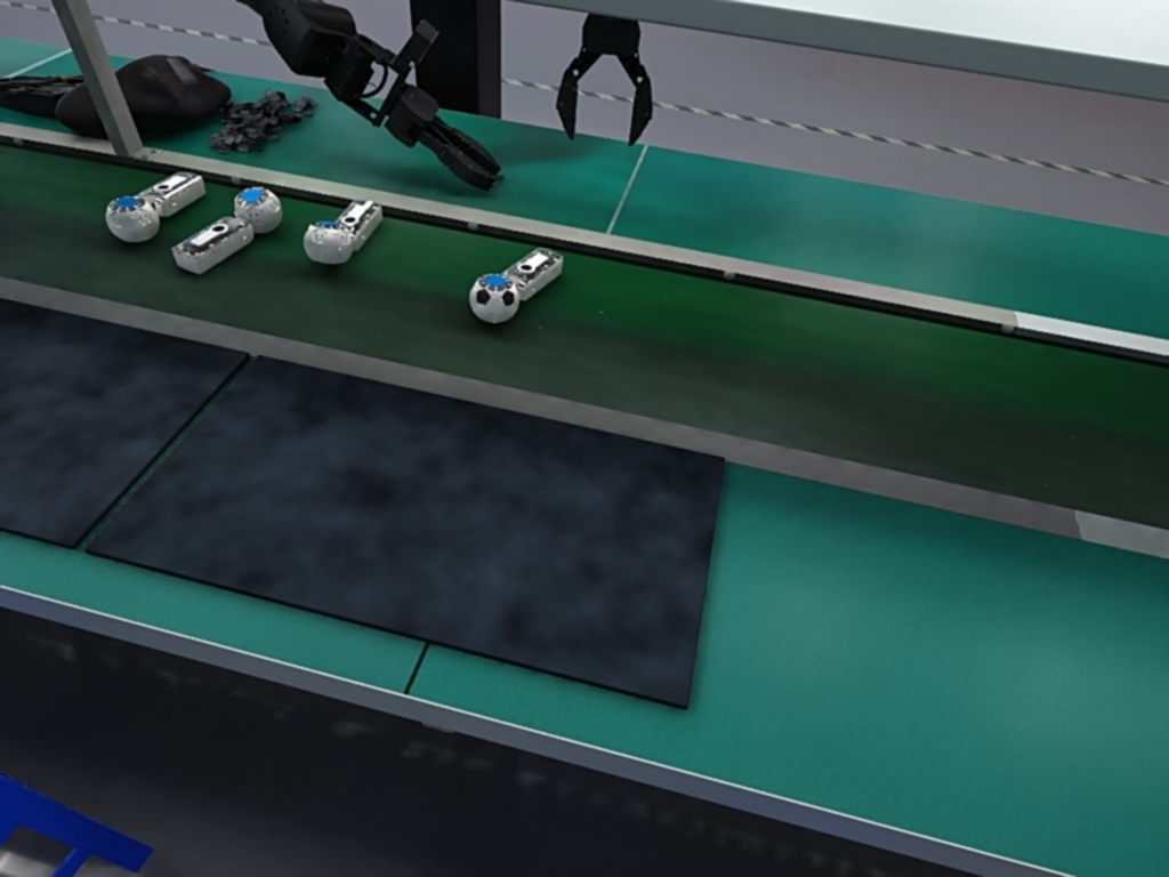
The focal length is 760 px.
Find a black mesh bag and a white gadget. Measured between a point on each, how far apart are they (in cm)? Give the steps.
Black mesh bag: pixel (178, 96), depth ≈ 128.0 cm
White gadget: pixel (123, 222), depth ≈ 104.4 cm
Offset in the image plane ≈ 28.5 cm
Depth offset = 128.0 - 104.4 = 23.6 cm
Total distance = √(offset in the image plane² + depth offset²) = √(28.5² + 23.6²) = 37.0 cm
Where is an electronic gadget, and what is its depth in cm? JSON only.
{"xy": [543, 267], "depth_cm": 105.2}
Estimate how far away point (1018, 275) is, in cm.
117.4
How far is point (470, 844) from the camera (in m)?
1.203
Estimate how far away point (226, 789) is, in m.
1.234
